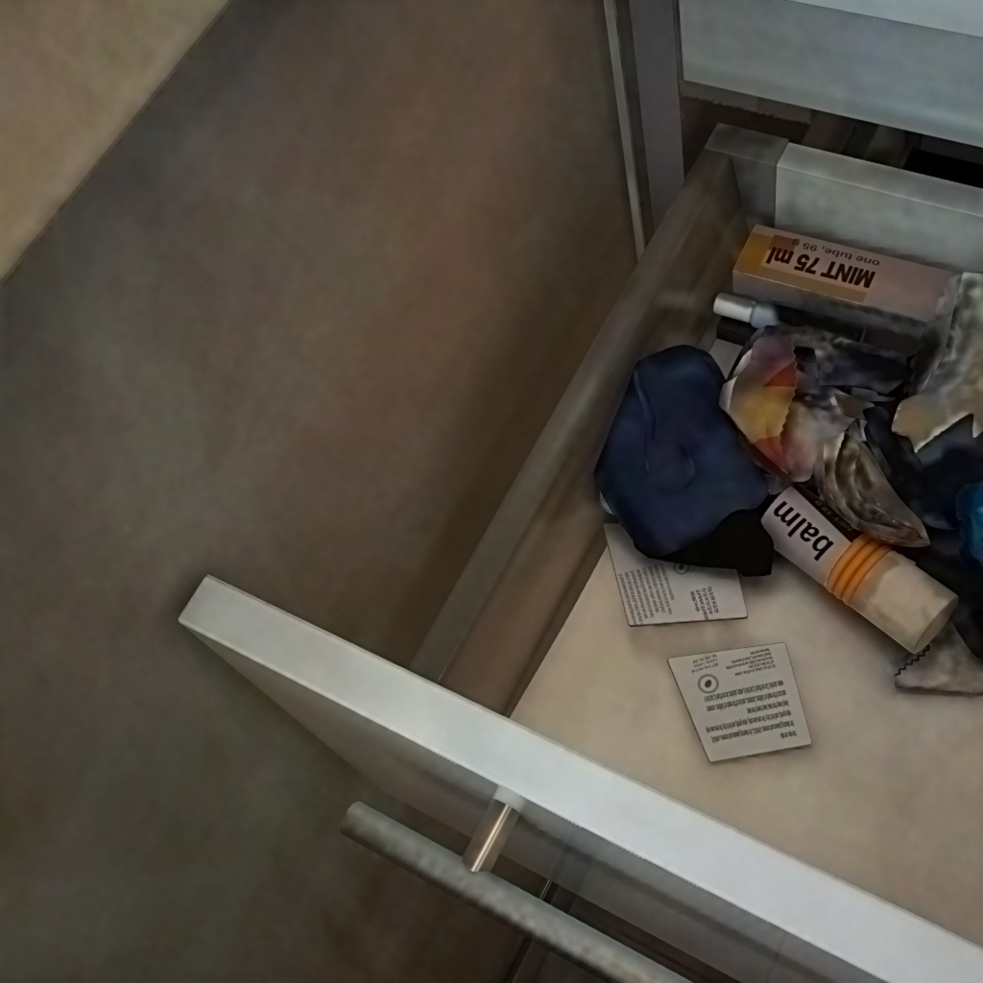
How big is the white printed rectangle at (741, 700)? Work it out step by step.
Real span ≈ 5.0 cm
Edge pixels: (687, 710), (798, 690)
Span in pixels = sqrt((798 - 687)^2 + (710 - 690)^2) = 113 px
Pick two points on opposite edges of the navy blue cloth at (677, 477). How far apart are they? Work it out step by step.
Real span ≈ 8.7 cm
Edge pixels: (634, 367), (702, 539)
Span in pixels = sqrt((702 - 634)^2 + (539 - 367)^2) = 185 px
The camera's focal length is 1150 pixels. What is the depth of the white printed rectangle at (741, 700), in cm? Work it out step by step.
Depth = focal length * real span / span in pixels = 1150 * 5.0 / 113 = 50.9 cm
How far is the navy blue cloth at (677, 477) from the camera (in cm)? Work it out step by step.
Depth = focal length * real span / span in pixels = 1150 * 8.7 / 185 = 54.1 cm
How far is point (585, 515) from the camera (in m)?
0.548
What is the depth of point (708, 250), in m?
0.584
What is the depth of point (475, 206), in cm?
47.1
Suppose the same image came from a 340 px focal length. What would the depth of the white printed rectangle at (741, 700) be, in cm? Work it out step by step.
Depth = focal length * real span / span in pixels = 340 * 5.0 / 113 = 15.0 cm
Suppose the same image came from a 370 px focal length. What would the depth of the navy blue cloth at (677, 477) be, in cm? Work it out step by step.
Depth = focal length * real span / span in pixels = 370 * 8.7 / 185 = 17.4 cm
